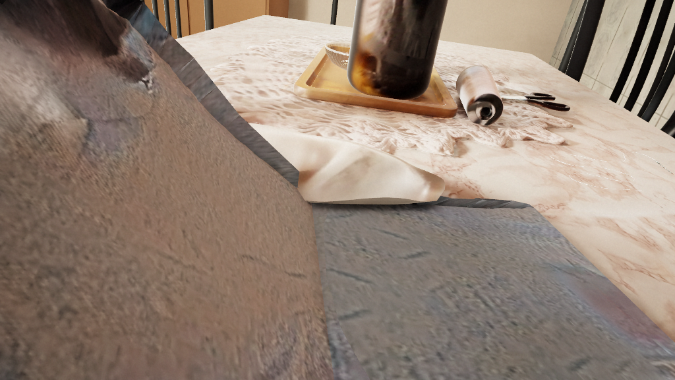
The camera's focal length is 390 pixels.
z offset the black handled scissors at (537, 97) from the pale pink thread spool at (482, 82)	0.128 m
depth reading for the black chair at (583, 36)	0.962 m
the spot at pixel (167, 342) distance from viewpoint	0.100 m
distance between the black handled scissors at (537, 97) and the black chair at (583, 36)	0.505 m
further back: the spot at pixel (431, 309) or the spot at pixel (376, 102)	the spot at pixel (376, 102)
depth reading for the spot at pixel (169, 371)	0.096 m
